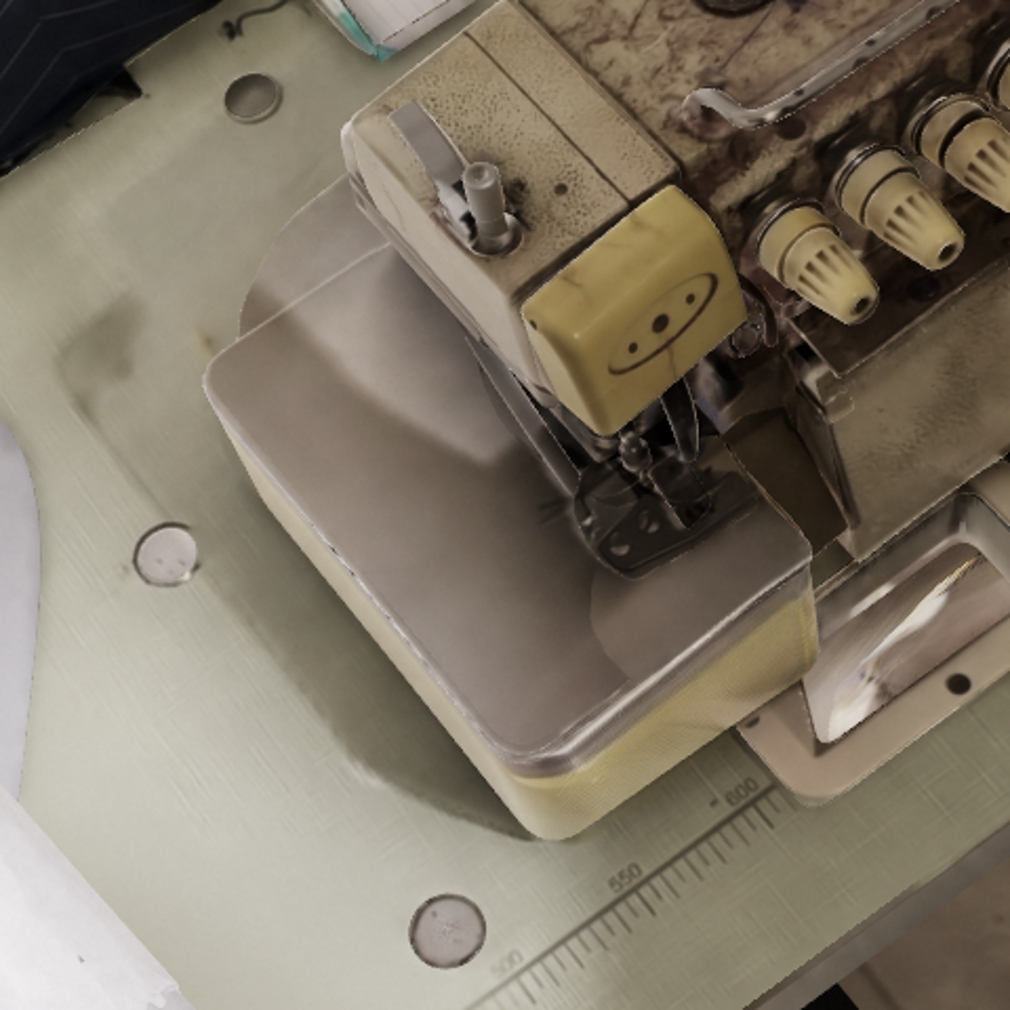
how long the beige overlock machine tension knob seen at column 897, row 217 in real life
A rough figure will do.
3 cm

Width across the beige overlock machine tension knob seen at column 897, row 217, please.
Options: 2 cm | 3 cm
2 cm

Along the viewing direction, how far away is the overlock machine cloth plate seen at column 726, row 581?
Options: 164 cm | 85 cm
85 cm

